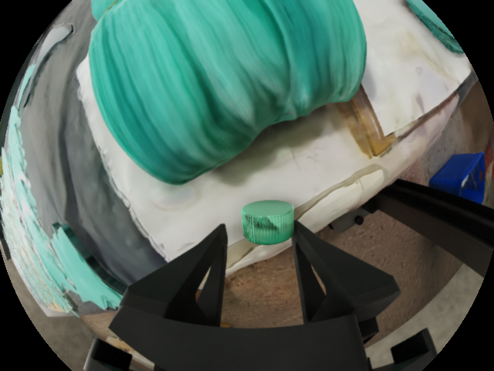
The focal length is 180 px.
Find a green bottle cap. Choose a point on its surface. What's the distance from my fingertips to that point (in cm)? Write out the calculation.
Where the fingertips would meet: at (259, 229), depth: about 11.4 cm
Green bottle cap: at (265, 228), depth: about 8.9 cm
Ahead = object depth - fingertip depth = 8.9 - 11.4 = -2.5 cm
Right of the fingertips: about 0.1 cm
Down from the fingertips: about -0.7 cm
Distance = sqrt(ahead^2 + right^2 + down^2) = sqrt((-2.5)^2 + 0.1^2 + (-0.7)^2) = 2.6 cm
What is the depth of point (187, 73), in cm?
5.1
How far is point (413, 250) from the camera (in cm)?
92.6
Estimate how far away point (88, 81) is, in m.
0.10
